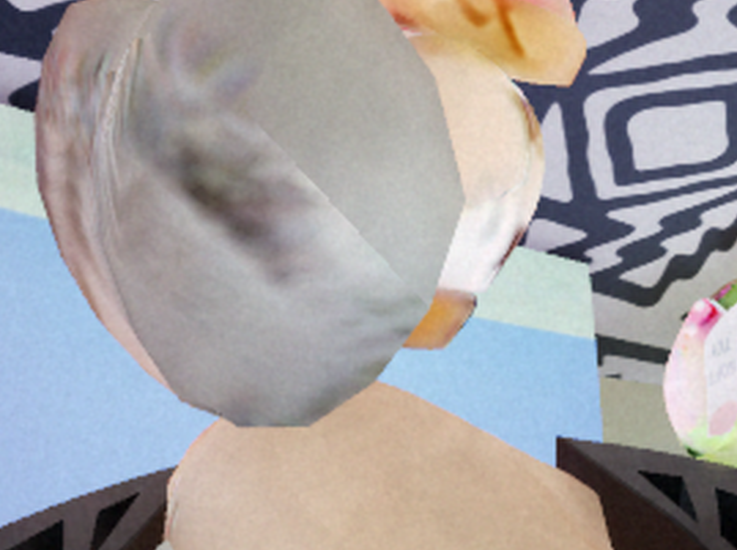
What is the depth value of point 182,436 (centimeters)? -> 26.6
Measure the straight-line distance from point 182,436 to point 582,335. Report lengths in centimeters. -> 19.7
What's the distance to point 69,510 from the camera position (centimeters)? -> 9.1
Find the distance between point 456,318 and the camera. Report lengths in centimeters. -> 20.9
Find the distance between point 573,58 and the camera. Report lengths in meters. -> 0.193
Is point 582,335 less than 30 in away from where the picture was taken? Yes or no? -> yes
